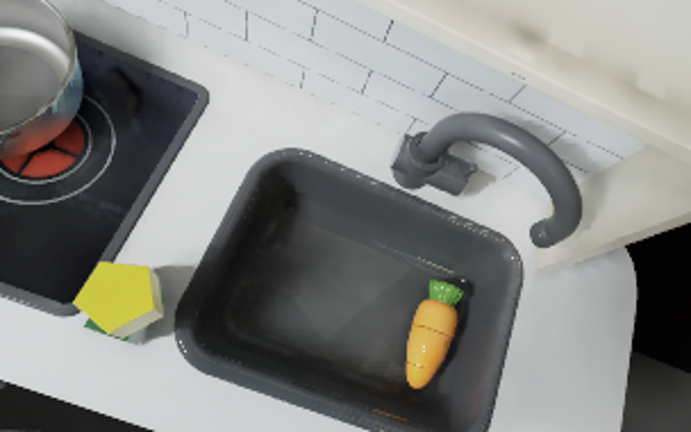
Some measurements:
Q: What distance is the tap spout seen at <553, 167> from the camera at? Round it. Don't use digits.
A: Thirty-one centimetres.
Q: What distance is the faucet seen at <446, 169> from the camera at? Round it. Don't use digits.
A: Forty-one centimetres.
Q: What distance is the orange carrot seen at <428, 328> from the camera at? Round it. Don't use digits.
A: Forty-four centimetres.
Q: What distance is the yellow block seen at <119, 301> from the camera at? Round it. Don't use digits.
A: Thirty-one centimetres.
